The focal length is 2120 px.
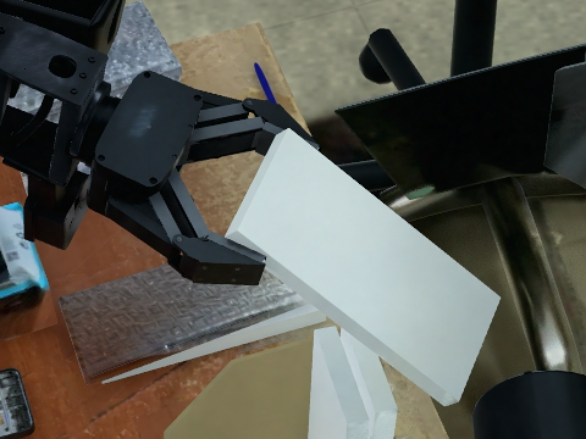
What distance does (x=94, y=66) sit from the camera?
127.4 cm

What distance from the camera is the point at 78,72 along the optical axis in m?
1.270

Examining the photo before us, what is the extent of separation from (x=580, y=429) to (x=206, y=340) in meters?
0.579

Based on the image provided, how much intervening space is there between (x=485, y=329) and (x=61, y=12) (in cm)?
33.3

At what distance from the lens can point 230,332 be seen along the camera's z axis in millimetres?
1643

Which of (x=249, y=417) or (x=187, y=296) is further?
(x=187, y=296)

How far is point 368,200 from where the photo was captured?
4.344 ft

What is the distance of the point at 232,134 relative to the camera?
4.306 ft

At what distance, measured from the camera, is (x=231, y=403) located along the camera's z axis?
1.467 metres

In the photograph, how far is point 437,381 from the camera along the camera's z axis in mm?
1314

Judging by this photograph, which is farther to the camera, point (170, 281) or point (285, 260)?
point (170, 281)

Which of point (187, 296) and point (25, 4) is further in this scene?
point (187, 296)

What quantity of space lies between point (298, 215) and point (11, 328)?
1.476 ft

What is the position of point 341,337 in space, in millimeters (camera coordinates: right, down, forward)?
(33, 80, 1430)

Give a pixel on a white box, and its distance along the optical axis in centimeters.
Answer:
(335, 272), 129.3 centimeters

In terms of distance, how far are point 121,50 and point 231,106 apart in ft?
1.511

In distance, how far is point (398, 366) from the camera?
131.3cm

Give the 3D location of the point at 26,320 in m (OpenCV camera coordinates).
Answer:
(-0.210, 0.079, 1.669)
